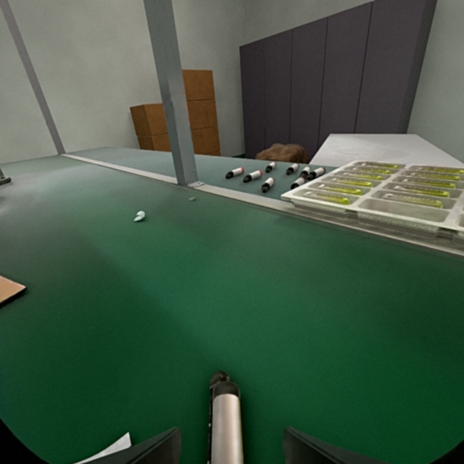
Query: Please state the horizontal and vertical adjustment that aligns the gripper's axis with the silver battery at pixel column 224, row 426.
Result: Left: 0.004m, down: 0.019m
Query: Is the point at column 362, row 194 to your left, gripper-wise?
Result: No
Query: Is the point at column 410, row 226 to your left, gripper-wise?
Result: No
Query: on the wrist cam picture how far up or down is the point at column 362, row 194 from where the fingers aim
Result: Up: 0.097m
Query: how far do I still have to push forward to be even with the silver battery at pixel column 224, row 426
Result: 0.021m
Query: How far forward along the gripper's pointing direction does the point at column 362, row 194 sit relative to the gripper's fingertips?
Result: 0.356m
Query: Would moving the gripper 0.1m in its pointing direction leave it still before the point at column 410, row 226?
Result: Yes
